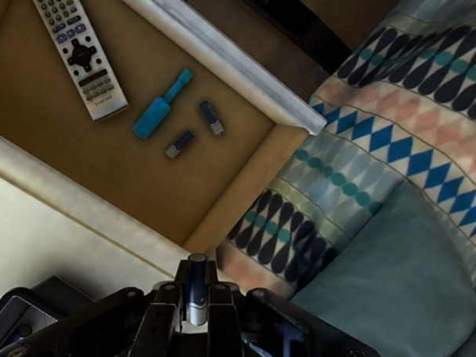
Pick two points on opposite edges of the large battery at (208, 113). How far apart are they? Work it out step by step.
Real size ≈ 5.0 cm
Edge pixels: (202, 102), (220, 134)
Apparent size = sqrt((220 - 202)^2 + (134 - 102)^2) = 37 px
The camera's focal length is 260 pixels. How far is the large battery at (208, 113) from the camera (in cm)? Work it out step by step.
Distance from the camera = focal length * real size / apparent size = 260 * 5.0 / 37 = 35.1 cm
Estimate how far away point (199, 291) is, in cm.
17.2
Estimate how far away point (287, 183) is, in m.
0.36
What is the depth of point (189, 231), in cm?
41.8
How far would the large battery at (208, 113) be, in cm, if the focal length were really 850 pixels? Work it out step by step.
Distance from the camera = focal length * real size / apparent size = 850 * 5.0 / 37 = 114.9 cm
